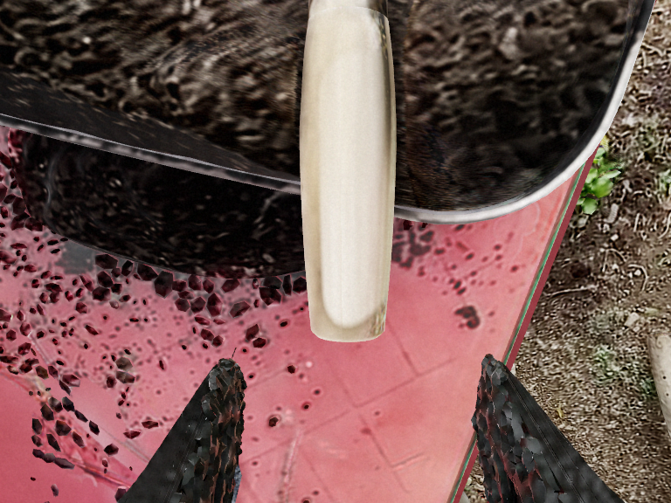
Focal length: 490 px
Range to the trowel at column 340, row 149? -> 0.153 metres
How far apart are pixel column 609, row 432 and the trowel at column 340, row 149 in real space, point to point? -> 1.187 metres
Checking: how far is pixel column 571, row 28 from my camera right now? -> 0.173 metres
